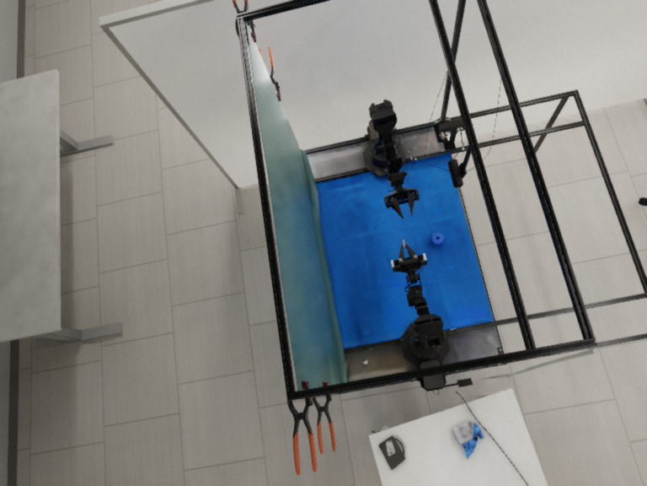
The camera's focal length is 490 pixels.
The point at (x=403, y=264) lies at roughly 2.01 m from the camera.
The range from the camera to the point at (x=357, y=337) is 2.27 m.
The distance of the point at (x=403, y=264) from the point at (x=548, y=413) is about 1.46 m.
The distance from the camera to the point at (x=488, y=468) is 2.06 m.
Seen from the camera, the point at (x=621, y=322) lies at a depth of 2.81 m.
